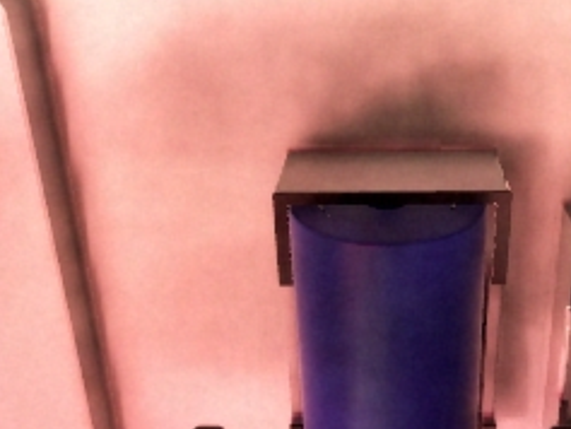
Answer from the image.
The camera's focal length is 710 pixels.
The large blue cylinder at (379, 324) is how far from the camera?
~110 mm
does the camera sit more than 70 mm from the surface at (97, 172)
Yes
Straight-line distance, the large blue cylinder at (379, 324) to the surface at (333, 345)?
~10 mm
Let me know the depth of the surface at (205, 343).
~157 mm
